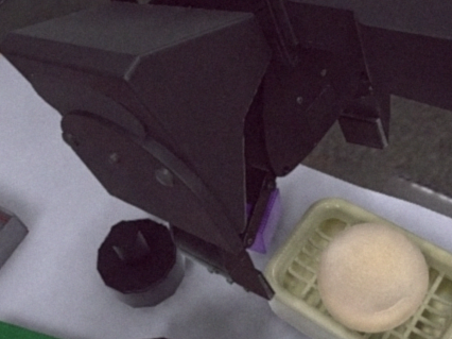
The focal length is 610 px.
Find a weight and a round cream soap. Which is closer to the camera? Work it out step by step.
Weight: pixel (133, 261), depth ≈ 41.5 cm
Round cream soap: pixel (378, 272), depth ≈ 36.1 cm
Compare the depths: 36.1 < 41.5
Answer: round cream soap
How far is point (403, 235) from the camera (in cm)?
37.6
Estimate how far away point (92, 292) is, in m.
0.452
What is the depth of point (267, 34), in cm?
22.1
